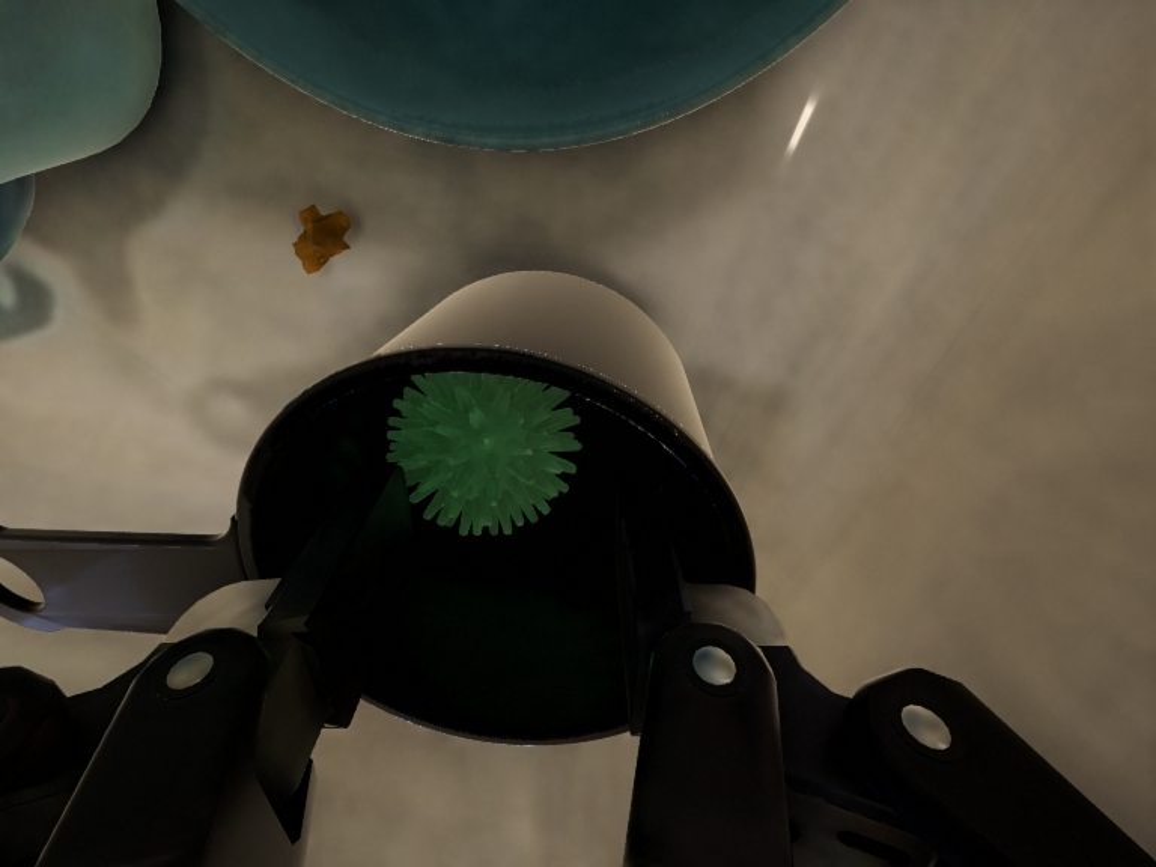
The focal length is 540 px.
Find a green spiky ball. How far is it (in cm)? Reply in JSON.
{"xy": [488, 414], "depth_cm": 10.4}
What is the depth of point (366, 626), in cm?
8.1
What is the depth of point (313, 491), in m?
0.095
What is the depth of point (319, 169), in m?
0.131
